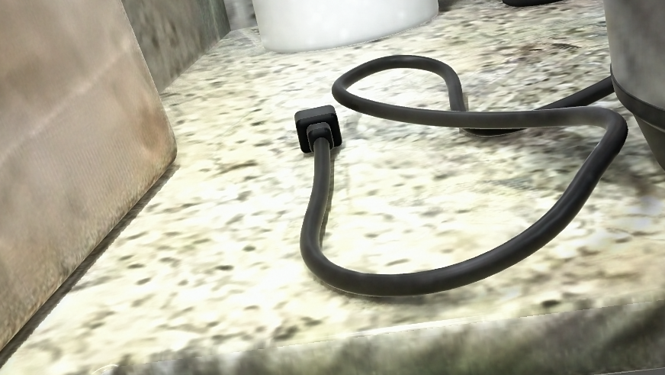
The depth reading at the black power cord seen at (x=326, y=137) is 0.55m.
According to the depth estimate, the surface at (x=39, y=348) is 0.40m from the camera.
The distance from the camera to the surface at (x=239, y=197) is 0.53m.
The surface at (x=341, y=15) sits 0.83m from the camera.
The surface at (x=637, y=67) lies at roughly 0.40m from the camera.
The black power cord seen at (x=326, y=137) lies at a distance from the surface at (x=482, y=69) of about 0.16m.
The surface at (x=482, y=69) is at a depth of 0.67m.
